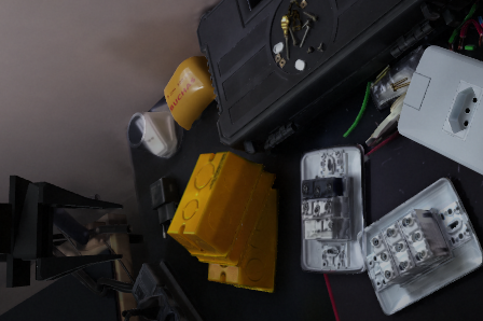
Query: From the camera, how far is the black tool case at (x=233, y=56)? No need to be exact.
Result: Roughly 86 cm.
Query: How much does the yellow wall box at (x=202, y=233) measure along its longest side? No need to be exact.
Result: Roughly 12 cm.
